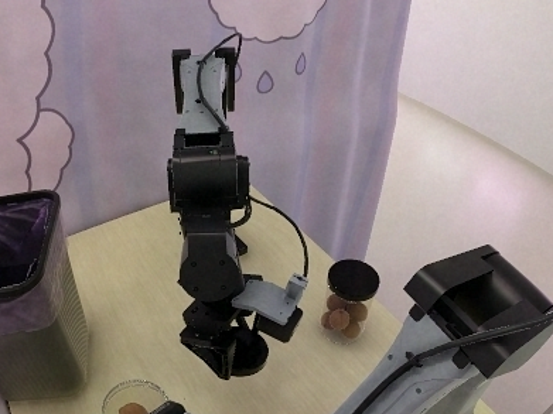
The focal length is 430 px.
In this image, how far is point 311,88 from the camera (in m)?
1.224

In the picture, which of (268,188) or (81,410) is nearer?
(81,410)

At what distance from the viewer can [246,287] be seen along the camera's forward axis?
1.654 ft

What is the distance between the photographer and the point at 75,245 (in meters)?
0.908

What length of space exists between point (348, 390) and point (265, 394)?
13.9 centimetres

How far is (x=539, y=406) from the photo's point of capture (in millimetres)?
1358

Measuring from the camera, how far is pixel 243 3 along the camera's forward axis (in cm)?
93.0

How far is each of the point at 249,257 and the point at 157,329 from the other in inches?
10.14

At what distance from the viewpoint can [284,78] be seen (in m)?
1.111

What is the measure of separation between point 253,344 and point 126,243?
1.606 feet

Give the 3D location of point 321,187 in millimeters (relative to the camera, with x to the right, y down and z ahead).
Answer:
(151, -67, 1437)

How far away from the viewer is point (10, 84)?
69.3 cm

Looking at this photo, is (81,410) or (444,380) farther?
(81,410)

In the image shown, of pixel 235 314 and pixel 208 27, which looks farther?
pixel 208 27

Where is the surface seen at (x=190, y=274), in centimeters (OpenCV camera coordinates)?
(-8.0, 6.2, 39.1)

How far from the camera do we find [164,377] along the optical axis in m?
0.656

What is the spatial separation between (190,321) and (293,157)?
2.723 ft

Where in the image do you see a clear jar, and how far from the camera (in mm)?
(342,312), 681 mm
